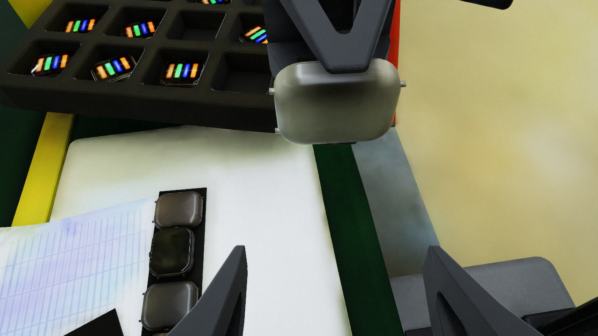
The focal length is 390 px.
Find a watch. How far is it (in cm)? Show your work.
Position in the image: (300, 119)
Edge pixels: (274, 105), (398, 99)
Apparent size = √((398 − 274)² + (105 − 99)²) = 124 px
True size ≈ 4.7 cm
Depth = focal length × true size / apparent size = 390 × 4.7 / 124 = 14.8 cm
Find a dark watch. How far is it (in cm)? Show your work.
Position in the image: (173, 241)
Edge pixels: (171, 228), (171, 276)
Apparent size = 276 − 228 = 48 px
True size ≈ 4.9 cm
Depth = focal length × true size / apparent size = 390 × 4.9 / 48 = 39.8 cm
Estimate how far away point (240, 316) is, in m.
0.123
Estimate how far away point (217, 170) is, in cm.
45.3
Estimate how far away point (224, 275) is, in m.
0.113
